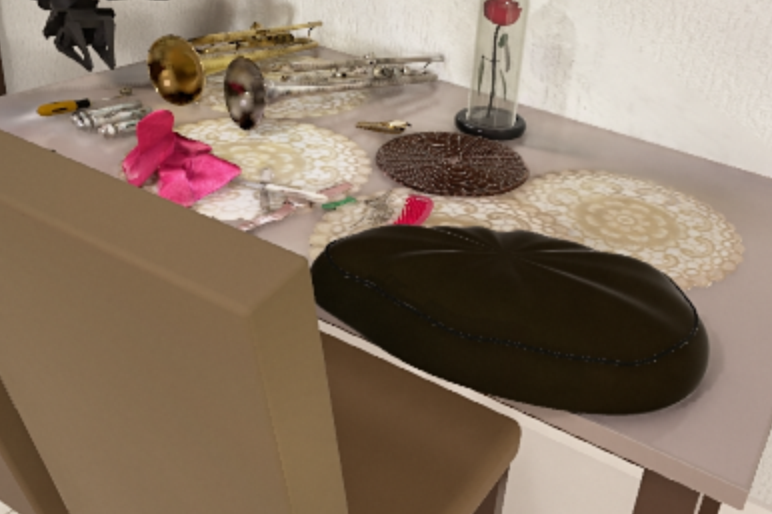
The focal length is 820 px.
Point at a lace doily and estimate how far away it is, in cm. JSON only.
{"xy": [637, 225], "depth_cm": 122.3}
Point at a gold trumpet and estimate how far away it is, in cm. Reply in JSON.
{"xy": [187, 67], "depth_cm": 145.8}
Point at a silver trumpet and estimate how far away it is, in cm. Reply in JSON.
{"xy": [249, 91], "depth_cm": 138.5}
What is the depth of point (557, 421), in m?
0.85
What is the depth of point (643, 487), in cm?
87.7
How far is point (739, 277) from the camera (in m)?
1.12
